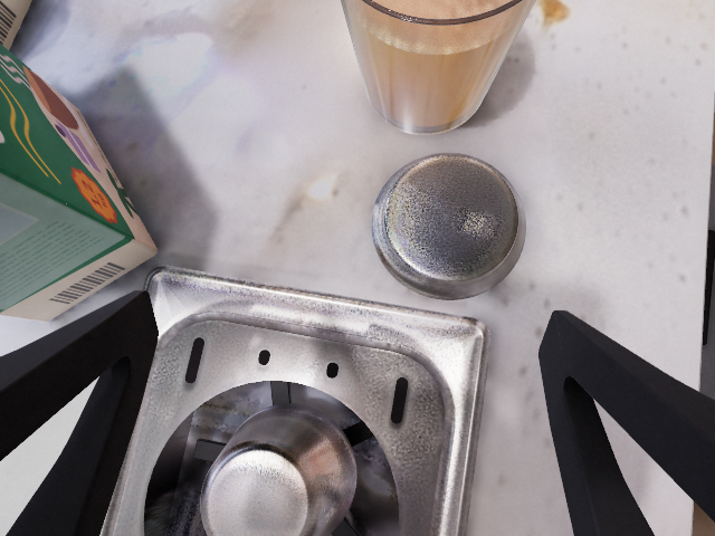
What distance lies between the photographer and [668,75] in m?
0.245

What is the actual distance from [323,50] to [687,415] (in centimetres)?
24.0

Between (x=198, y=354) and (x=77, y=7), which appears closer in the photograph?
(x=198, y=354)

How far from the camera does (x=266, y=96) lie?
0.258 meters

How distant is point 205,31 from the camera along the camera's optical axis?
268 mm

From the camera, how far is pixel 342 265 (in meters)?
0.238

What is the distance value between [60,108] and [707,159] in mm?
298

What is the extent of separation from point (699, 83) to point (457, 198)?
0.438 ft

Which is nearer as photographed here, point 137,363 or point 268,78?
point 137,363

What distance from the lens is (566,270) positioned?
23.0 cm

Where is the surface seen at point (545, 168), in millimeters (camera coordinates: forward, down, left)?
(240, -47, -89)

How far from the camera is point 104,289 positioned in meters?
0.243

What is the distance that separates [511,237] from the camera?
22.1 cm

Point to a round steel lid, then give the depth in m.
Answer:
(438, 246), 0.222 m

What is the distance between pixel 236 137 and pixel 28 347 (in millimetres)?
190

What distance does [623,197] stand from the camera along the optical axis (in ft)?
0.771

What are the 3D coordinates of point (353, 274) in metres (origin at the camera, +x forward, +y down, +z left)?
(0.236, 0.003, 0.002)

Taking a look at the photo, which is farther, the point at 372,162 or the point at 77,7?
the point at 77,7
